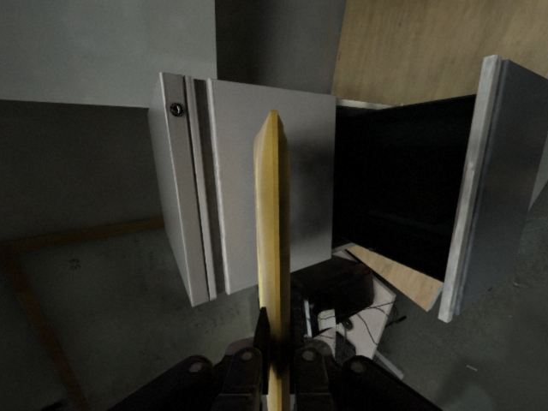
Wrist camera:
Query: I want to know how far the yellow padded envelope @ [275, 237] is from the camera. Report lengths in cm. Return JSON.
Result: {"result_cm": 9.4}
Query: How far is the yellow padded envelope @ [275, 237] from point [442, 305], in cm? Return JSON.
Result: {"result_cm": 40.3}
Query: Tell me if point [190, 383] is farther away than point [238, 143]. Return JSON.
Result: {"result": false}
